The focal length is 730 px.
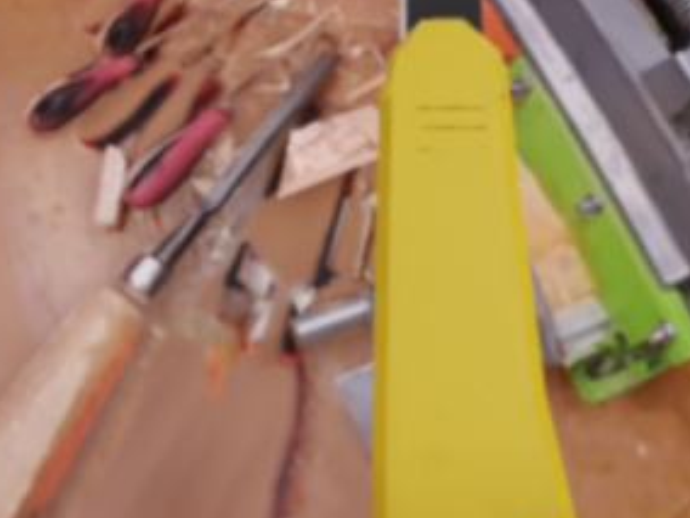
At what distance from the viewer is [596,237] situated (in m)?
0.250

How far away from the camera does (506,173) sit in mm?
122

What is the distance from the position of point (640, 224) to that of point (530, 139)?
0.059m

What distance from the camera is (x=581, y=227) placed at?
25.6 cm

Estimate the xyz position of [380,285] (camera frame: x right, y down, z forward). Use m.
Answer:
(0.006, 0.004, 0.121)

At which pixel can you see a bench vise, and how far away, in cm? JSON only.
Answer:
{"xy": [674, 266], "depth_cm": 22.3}

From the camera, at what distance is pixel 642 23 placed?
23.0 centimetres

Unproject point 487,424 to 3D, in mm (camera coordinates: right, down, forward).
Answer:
(22, 26, 111)

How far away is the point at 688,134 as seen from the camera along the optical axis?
0.681ft

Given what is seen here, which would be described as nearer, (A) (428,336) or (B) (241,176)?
(A) (428,336)

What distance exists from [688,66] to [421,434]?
0.153 metres

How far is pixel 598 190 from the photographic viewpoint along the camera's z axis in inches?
9.41

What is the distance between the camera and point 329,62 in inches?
12.47

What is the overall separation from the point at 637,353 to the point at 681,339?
59 millimetres

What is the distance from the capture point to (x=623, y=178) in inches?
9.21
